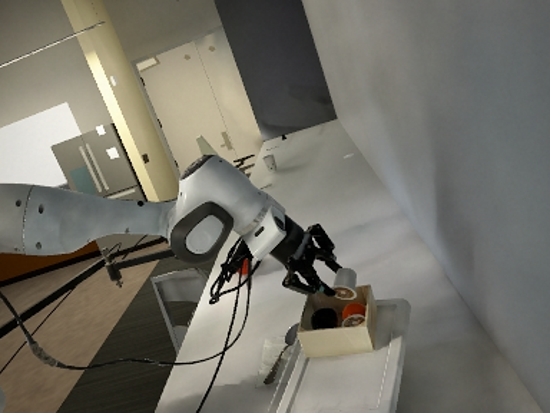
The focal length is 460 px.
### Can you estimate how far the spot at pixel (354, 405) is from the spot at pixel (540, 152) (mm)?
467

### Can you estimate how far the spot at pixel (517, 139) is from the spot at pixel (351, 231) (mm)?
1200

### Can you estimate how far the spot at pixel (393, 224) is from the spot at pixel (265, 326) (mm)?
635

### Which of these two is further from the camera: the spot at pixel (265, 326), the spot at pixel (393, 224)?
spot at pixel (393, 224)

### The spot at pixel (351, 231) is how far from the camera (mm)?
1705

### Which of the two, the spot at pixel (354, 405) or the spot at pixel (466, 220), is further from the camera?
spot at pixel (466, 220)

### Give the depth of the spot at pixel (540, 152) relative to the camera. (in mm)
472

